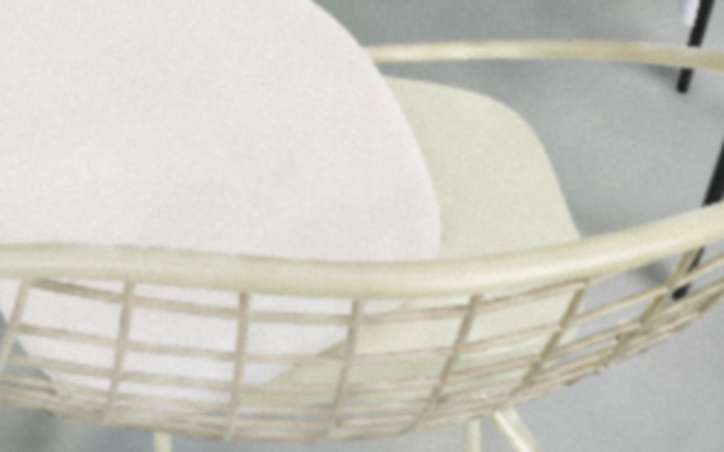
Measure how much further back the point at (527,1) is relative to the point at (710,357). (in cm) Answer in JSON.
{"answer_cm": 36.1}
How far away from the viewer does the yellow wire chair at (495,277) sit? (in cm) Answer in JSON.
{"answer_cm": 44.0}
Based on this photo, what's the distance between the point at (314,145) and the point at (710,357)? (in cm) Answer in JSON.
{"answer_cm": 66.1}
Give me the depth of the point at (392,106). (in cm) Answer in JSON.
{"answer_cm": 87.0}
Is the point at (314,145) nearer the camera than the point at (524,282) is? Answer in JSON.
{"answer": false}
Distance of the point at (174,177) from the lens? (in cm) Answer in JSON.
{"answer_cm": 81.0}
